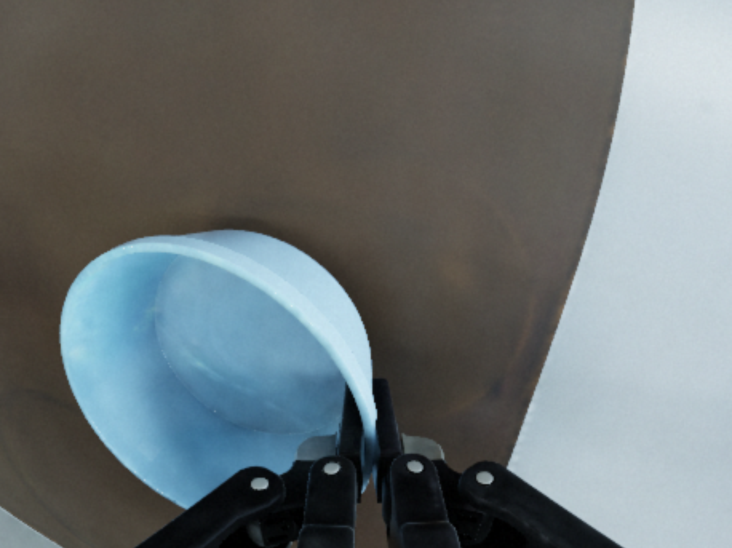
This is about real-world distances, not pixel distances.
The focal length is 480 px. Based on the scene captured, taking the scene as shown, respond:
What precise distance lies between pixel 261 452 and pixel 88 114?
193mm

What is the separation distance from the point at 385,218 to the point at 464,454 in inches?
5.09

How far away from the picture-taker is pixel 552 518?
0.097m

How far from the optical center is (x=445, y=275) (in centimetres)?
20.5

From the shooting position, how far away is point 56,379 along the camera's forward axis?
0.302 meters

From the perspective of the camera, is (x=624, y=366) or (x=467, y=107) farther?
(x=624, y=366)

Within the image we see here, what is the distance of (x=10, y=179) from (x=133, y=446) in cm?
20.0

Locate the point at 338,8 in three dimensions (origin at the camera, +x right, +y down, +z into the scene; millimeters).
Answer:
(-10, -107, 173)

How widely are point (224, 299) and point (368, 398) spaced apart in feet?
0.263

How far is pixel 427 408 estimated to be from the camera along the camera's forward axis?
0.231 meters

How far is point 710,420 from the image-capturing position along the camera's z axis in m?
0.199

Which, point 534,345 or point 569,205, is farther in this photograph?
point 534,345

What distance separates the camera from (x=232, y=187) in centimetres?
21.2

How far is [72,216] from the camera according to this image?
0.241 metres

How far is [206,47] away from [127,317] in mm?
123

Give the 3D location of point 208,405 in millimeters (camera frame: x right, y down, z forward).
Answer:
(-72, 60, 205)

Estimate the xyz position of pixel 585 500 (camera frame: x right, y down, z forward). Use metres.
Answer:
(0.128, 0.129, 0.234)

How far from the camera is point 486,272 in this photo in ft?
0.655

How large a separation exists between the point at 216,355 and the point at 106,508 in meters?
0.300

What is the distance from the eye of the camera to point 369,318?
0.221 meters
